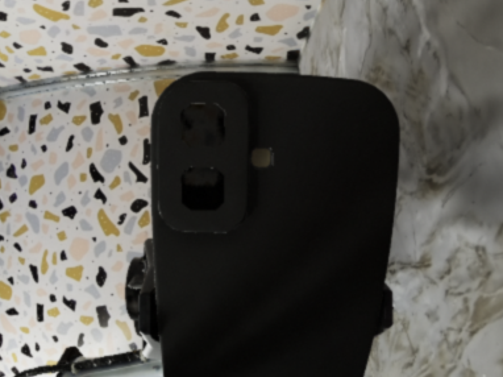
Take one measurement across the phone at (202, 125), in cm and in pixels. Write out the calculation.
Physical size ≈ 1.2 cm
Opposite edges: (181, 125), (225, 125)
Size in pixels = 225 − 181 = 44 px
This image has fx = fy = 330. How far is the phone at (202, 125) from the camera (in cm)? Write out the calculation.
Distance from the camera = focal length × physical size / size in pixels = 330 × 1.2 / 44 = 9.0 cm
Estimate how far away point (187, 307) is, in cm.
9.9
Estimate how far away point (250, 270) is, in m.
0.097
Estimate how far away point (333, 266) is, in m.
0.097
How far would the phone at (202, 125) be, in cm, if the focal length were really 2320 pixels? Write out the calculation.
Distance from the camera = focal length × physical size / size in pixels = 2320 × 1.2 / 44 = 63.3 cm
